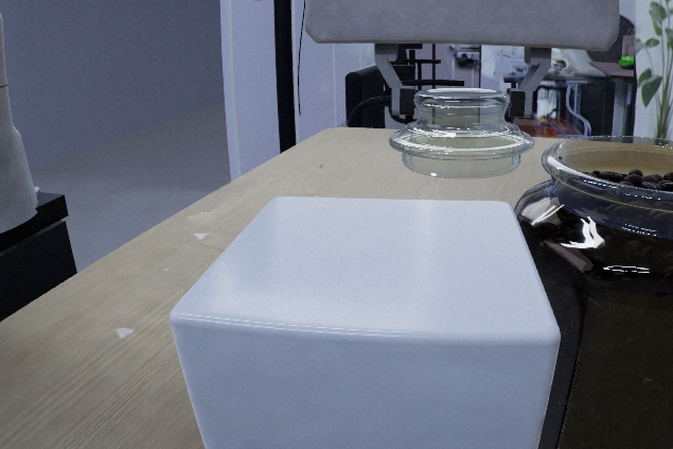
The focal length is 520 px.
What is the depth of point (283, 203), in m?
0.11
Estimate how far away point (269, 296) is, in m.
0.07
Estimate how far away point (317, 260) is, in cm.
8.6
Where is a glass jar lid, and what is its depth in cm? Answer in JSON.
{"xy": [432, 141], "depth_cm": 30.7}
